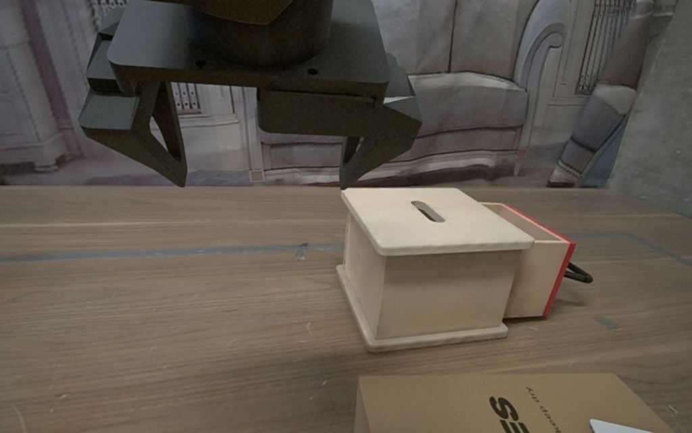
The light wooden box has a width of 20.4 cm.
From the viewpoint of this photo, the light wooden box is 30.7 cm away.
